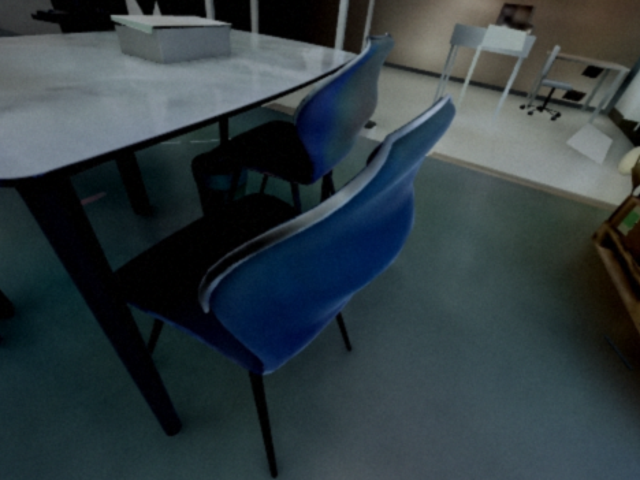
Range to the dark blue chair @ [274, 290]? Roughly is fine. 33 centimetres
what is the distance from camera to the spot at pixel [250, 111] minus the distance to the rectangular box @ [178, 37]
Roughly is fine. 198 centimetres
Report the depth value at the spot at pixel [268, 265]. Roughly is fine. 31 centimetres
